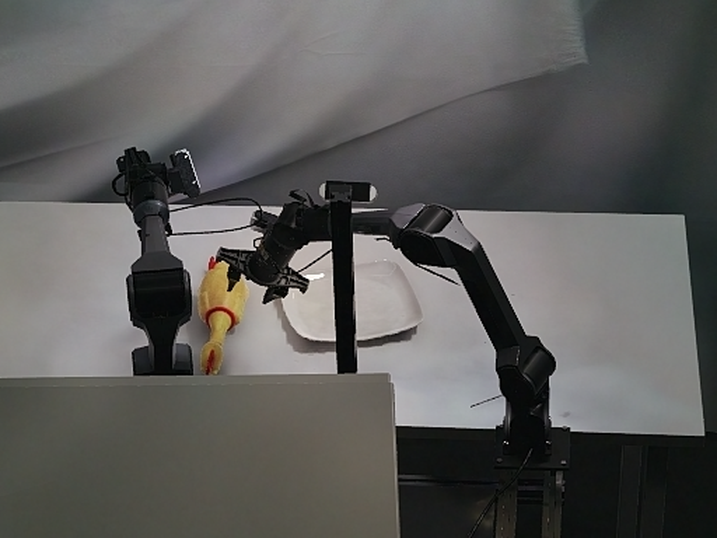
<question>Looking at this photo, what's the depth of the yellow rubber chicken seen at (217, 317)?</question>
<answer>422 cm</answer>
<question>Looking at this photo, what's the depth of the spot at pixel (646, 428)?</question>
<answer>403 cm</answer>
<question>Looking at this photo, what's the depth of the spot at pixel (625, 299)?</question>
<answer>435 cm</answer>
<question>Looking at this photo, what's the depth of the spot at pixel (164, 331)?</question>
<answer>369 cm</answer>
